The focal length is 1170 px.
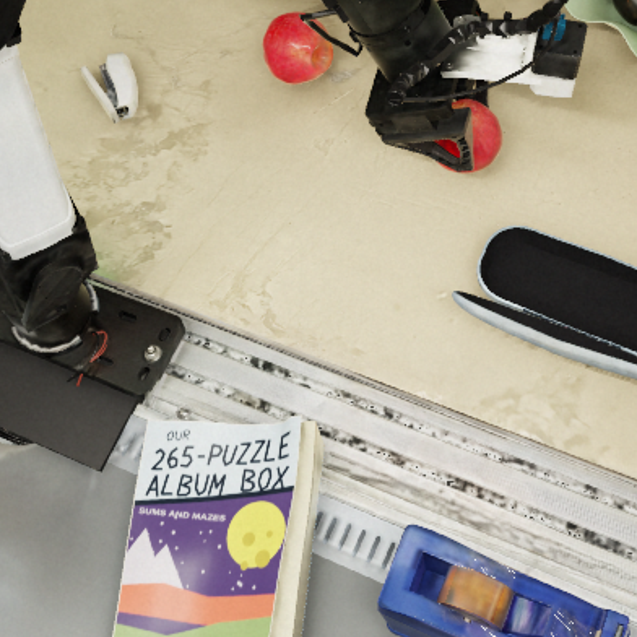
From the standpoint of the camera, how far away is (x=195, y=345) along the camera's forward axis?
909 millimetres

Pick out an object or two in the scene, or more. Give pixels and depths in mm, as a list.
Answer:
- book [242,483]: 827 mm
- blue case [615,317]: 871 mm

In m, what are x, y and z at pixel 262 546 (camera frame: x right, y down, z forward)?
(-0.038, 0.155, 0.800)

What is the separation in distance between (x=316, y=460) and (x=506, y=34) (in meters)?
0.32

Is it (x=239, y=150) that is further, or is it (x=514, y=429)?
(x=239, y=150)

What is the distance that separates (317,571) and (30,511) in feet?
0.72

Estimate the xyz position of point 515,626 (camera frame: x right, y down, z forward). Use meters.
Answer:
(0.122, 0.192, 0.749)

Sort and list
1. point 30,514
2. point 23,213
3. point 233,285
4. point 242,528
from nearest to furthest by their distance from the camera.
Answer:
point 23,213 < point 242,528 < point 30,514 < point 233,285

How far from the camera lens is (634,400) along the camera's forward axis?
852mm

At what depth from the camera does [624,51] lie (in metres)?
0.97

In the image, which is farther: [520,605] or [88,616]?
[88,616]

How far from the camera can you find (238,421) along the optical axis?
34.60 inches

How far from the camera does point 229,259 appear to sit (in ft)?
3.07

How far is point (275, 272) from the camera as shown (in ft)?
3.04

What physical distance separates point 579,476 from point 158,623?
30.8 centimetres

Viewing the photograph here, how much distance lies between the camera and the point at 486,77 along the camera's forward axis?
807 mm

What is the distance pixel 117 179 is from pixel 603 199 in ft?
1.29

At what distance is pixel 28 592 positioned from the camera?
840 mm
